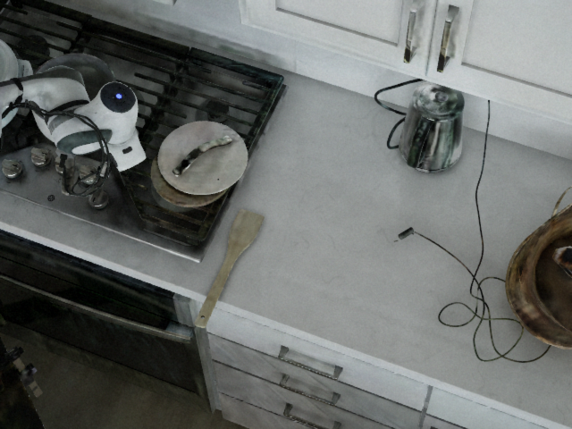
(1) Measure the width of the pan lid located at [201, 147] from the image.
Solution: Roughly 0.20 metres.
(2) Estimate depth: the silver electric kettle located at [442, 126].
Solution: It's about 2.36 metres away.
